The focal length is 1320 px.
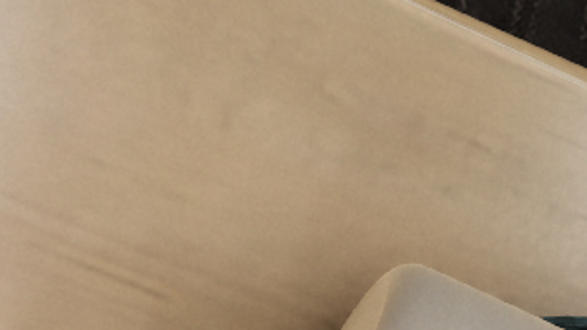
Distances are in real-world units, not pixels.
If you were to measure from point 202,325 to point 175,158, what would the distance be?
0.042 meters

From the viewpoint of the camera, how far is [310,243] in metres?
0.334

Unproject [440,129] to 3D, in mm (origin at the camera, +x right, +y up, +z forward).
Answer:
(37, 9, 337)

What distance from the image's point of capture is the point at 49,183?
325mm

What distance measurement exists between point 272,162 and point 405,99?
0.037 meters

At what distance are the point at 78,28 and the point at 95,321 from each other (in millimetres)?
72

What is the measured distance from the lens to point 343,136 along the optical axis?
1.095ft

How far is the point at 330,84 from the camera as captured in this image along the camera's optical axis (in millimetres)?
333

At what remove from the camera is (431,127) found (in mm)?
336

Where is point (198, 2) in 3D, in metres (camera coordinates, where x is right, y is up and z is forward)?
(-0.023, 0.040, 0.328)

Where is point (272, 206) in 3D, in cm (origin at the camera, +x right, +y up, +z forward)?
(-0.5, -1.0, 33.2)

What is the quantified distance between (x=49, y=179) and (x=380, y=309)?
9.3cm

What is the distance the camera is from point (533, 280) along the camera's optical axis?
341 mm

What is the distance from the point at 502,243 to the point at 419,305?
0.075m

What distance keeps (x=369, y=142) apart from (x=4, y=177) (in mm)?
91

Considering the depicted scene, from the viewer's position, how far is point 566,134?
0.341 meters

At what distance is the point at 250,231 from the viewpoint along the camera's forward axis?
1.088ft

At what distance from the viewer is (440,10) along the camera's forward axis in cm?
33.6
